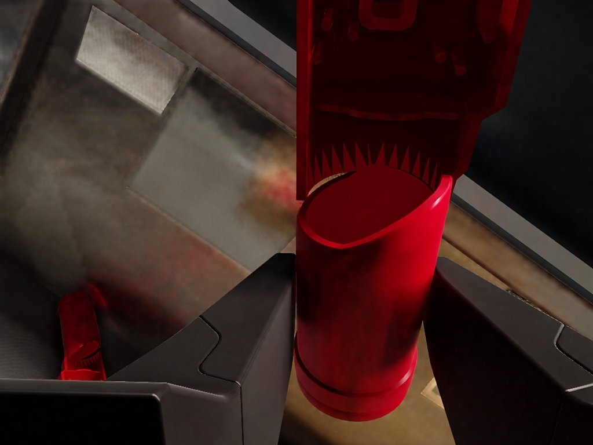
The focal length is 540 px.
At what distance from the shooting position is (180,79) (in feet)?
1.17

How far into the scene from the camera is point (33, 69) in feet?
1.23

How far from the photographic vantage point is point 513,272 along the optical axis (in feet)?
1.14

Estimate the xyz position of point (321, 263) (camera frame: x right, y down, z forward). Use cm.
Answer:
(0.4, 0.7, 9.1)

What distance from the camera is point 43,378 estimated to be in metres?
0.38

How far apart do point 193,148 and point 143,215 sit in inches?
2.70

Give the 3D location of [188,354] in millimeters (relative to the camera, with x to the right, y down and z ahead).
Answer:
(-13, 16, 66)

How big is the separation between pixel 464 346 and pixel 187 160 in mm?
316

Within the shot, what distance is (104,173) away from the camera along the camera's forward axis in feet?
1.30

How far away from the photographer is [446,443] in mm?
419

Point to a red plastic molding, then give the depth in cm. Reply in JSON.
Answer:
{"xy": [407, 121], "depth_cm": 9.7}

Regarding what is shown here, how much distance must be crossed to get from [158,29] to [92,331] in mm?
221

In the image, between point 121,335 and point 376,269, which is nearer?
point 376,269

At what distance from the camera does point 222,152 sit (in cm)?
37.0

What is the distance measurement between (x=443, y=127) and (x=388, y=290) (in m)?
0.03

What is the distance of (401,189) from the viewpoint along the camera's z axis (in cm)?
10.4

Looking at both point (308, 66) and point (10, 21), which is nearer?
point (308, 66)

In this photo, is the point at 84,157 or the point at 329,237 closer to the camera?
the point at 329,237
